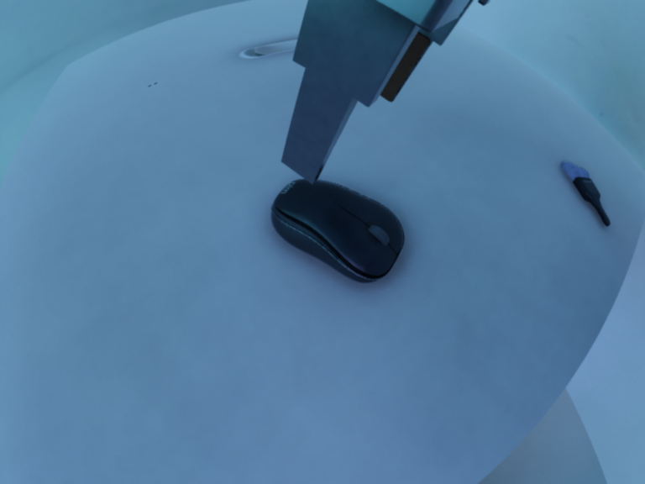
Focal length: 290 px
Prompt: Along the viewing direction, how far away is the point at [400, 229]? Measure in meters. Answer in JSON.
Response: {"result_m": 0.198}

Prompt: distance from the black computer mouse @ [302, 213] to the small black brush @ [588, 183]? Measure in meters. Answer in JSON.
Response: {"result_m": 0.376}

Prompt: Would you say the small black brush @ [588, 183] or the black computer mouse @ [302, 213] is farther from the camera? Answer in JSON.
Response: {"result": "small black brush"}

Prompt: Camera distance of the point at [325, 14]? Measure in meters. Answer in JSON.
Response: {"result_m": 0.052}

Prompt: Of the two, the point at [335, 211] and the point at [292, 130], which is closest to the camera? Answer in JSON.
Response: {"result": "point at [292, 130]"}

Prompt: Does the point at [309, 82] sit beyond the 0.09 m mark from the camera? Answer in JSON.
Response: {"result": false}

